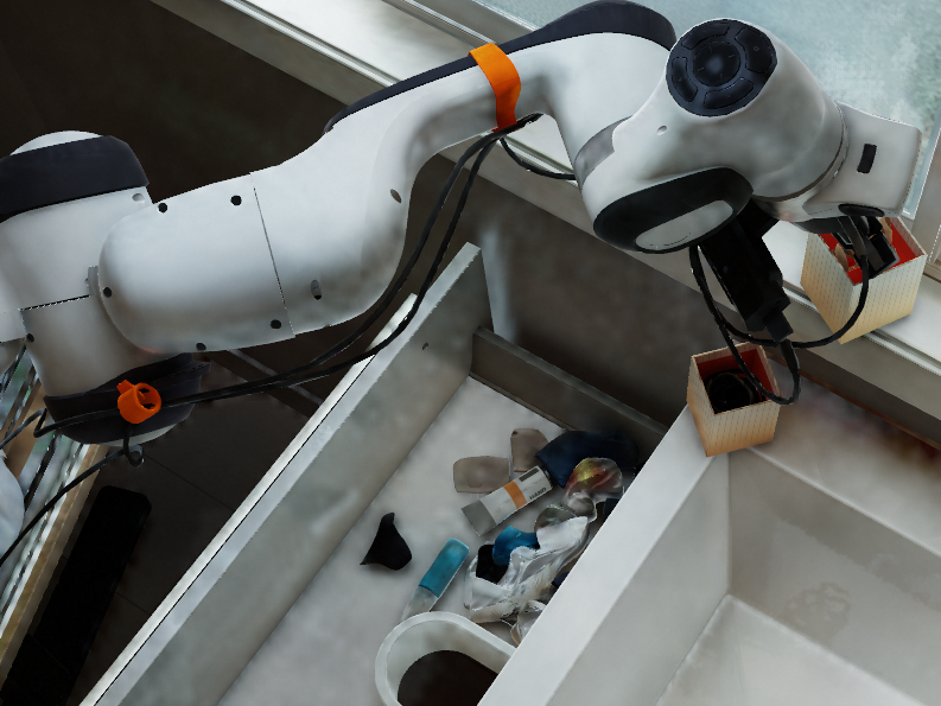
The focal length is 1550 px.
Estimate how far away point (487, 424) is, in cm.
173.9
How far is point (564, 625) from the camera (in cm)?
135.3
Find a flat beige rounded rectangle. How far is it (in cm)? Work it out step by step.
Position in the image: (493, 469)
Opposite edges: (453, 474), (509, 474)
Apparent size = 509 − 453 = 56 px
Physical size ≈ 6.3 cm
Distance from the camera = focal length × physical size ÷ apparent size = 1550 × 6.3 ÷ 56 = 174.4 cm
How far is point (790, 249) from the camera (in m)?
1.38
